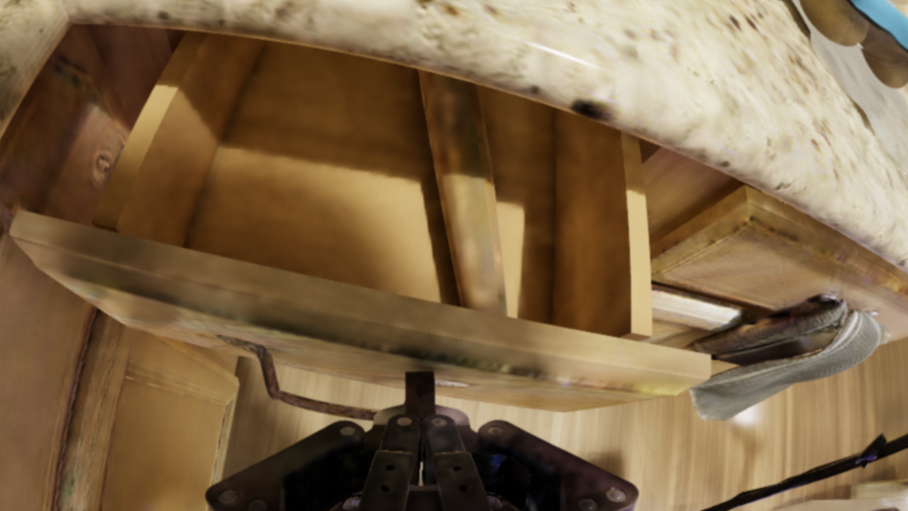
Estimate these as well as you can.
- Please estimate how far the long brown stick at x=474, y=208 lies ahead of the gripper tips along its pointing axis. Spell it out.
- eighty-three millimetres
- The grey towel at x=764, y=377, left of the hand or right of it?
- right
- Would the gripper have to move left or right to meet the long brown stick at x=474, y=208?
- right
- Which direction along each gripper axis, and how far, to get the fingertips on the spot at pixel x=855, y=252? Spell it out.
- right: three hundred thirty-nine millimetres, up: fifty-one millimetres and forward: sixty-five millimetres
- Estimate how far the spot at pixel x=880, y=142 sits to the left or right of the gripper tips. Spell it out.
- right: three hundred twenty-three millimetres
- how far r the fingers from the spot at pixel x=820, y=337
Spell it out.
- four hundred millimetres
